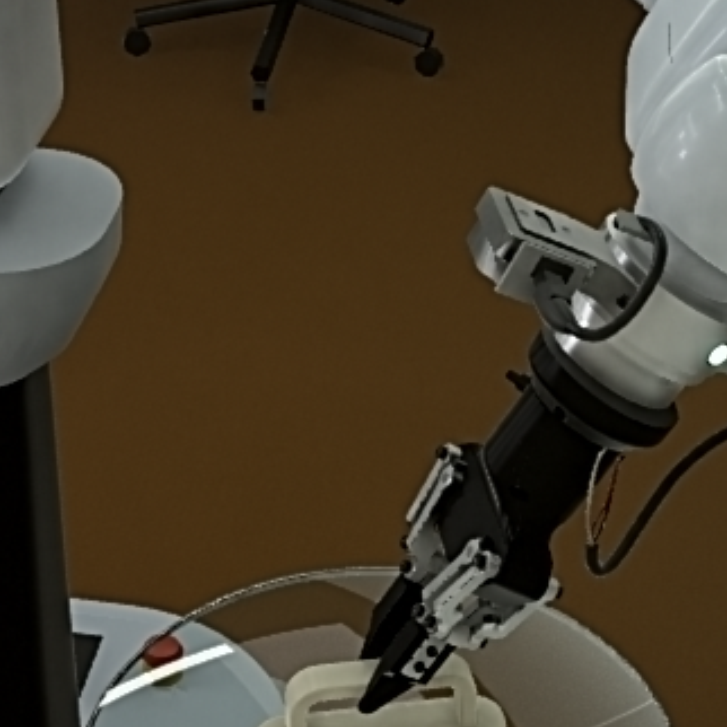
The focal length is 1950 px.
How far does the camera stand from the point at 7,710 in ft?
4.883

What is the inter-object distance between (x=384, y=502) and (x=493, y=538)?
1877mm

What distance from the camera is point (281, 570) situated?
256.9cm

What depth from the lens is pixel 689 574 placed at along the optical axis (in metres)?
2.573

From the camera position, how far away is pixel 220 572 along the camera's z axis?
256.3cm

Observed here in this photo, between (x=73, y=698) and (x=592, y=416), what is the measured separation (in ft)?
3.010

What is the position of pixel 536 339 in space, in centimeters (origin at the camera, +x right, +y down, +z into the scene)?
(7.2, -1.0, 81.3)

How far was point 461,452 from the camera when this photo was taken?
0.881 m

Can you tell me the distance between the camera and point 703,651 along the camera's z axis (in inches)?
96.24

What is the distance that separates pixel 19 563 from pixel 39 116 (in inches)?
13.37

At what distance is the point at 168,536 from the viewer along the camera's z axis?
8.616 ft

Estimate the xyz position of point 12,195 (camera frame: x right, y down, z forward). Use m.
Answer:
(-0.244, -0.117, 1.357)

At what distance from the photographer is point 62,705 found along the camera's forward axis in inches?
61.81

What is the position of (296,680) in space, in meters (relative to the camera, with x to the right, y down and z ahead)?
(-0.030, 0.145, 0.888)

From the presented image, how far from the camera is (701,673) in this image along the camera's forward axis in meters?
2.409
